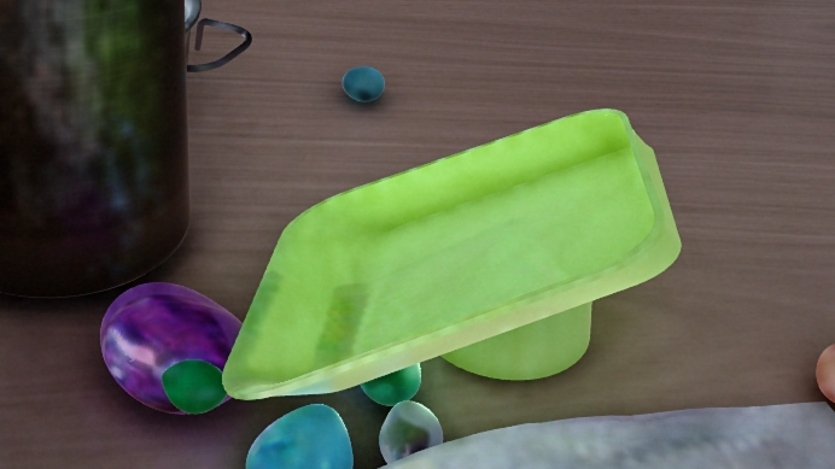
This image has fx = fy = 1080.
Actual length of the green tray, please. (Unit: meters)
Answer:
0.098 m
Identify whichever of the small teal rounded toy located at (362,84) and the green tray lies farther from the camera.
Answer:
the small teal rounded toy
Distance of the teal rounded toy located at (310,447) from the lens? (Unit: meters)
Answer:
0.225 m
I'd like to know the width of the small teal rounded toy located at (362,84). (Unit: meters)
Answer:
0.015 m
